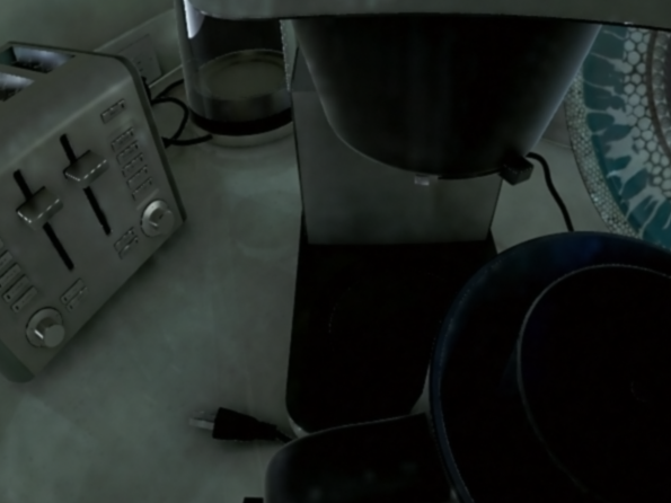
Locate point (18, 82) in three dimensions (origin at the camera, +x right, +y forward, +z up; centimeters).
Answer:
(-28.8, 34.6, 14.7)

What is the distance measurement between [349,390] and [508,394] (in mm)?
211

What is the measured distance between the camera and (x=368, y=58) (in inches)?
5.58

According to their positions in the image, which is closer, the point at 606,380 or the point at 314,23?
the point at 606,380

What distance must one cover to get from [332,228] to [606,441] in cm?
31.2

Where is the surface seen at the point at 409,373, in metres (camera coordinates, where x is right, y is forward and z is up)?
(0.054, 0.332, -0.088)

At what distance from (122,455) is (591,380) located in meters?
0.333

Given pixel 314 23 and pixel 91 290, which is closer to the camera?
pixel 314 23

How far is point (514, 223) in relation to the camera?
47.4 cm

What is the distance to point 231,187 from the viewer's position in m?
0.528

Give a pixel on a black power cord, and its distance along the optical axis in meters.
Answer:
[234, 423], 0.320 meters

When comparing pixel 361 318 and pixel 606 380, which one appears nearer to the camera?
pixel 606 380

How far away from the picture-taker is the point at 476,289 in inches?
5.88

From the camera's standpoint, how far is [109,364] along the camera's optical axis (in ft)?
1.235

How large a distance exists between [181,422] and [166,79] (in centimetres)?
58.9

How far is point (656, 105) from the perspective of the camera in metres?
0.366

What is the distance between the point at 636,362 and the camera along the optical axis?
0.122 meters

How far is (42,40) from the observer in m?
0.506
